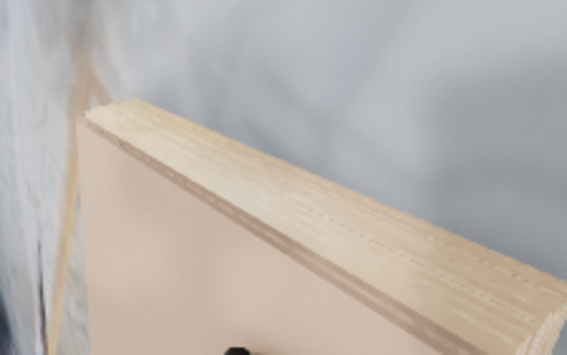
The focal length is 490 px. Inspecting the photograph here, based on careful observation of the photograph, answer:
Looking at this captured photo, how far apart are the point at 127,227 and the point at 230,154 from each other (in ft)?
0.133

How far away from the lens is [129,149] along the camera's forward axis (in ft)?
0.427

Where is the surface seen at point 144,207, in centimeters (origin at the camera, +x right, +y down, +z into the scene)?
(-3.7, 0.8, 12.7)

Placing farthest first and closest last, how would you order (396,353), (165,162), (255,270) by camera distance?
(165,162)
(255,270)
(396,353)

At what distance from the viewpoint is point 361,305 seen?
3.16 inches

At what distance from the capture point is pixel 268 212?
9.8 cm

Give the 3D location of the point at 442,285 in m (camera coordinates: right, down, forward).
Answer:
(0.023, 0.017, 0.080)

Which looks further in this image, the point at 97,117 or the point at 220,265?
the point at 97,117

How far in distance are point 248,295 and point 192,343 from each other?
0.033 m

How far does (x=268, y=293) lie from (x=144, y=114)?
0.260ft

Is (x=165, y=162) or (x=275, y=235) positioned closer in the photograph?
(x=275, y=235)

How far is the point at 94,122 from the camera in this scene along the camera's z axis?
149 millimetres

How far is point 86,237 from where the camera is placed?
0.537 feet

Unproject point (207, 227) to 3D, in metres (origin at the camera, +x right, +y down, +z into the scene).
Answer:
(-0.017, 0.011, 0.107)

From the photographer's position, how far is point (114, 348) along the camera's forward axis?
0.548 ft

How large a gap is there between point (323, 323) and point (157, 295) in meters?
0.062

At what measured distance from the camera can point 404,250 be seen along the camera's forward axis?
0.088m

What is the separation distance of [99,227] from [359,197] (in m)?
0.091

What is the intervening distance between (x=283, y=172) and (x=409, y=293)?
44mm

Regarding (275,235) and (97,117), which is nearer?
(275,235)

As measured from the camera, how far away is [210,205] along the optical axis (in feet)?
0.345

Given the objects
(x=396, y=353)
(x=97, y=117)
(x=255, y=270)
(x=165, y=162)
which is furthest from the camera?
(x=97, y=117)

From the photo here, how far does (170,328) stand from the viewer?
13.2 cm
